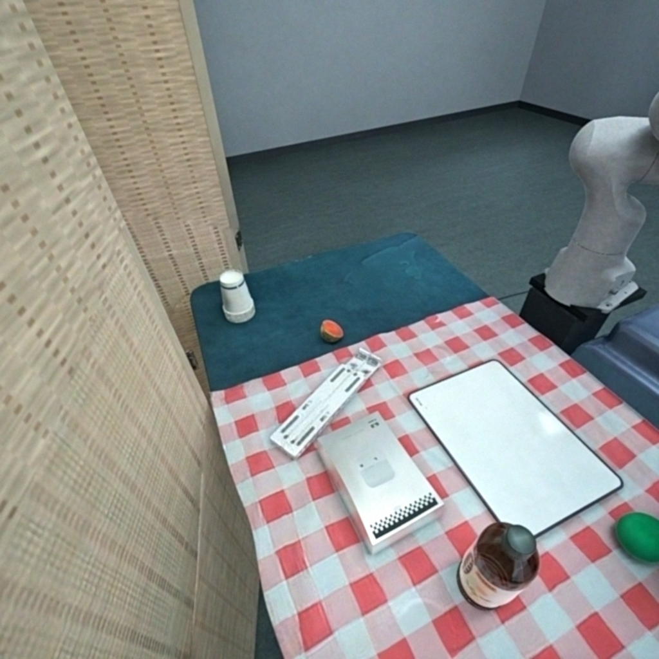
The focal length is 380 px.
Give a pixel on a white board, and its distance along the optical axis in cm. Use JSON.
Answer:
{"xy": [491, 431], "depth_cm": 68.2}

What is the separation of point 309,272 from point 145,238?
42.9 cm

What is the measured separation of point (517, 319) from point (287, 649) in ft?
2.537

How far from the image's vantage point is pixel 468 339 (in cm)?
85.3

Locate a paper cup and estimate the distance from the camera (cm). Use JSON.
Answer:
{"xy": [236, 295], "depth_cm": 87.8}

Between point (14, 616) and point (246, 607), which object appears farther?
point (246, 607)

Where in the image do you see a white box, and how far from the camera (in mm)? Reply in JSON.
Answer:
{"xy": [372, 493], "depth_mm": 568}

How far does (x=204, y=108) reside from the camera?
2.745 feet

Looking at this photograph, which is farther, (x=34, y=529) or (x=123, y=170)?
(x=123, y=170)

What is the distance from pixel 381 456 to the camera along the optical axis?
61.2cm

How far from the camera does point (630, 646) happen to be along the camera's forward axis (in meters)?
0.466

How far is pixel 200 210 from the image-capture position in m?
0.968

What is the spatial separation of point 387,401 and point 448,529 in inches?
9.57

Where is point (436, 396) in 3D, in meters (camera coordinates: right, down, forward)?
(0.210, 0.131, 0.742)

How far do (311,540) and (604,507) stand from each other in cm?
45.7

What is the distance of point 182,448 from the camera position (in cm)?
62.7

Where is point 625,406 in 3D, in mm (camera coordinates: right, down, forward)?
(554, 144, 706)

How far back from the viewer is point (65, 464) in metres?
0.356

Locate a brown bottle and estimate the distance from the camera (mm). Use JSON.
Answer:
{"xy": [482, 587], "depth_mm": 440}

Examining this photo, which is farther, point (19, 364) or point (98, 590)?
point (98, 590)

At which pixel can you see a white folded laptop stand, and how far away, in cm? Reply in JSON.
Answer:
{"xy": [327, 396], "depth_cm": 73.8}

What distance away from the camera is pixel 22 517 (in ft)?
1.005
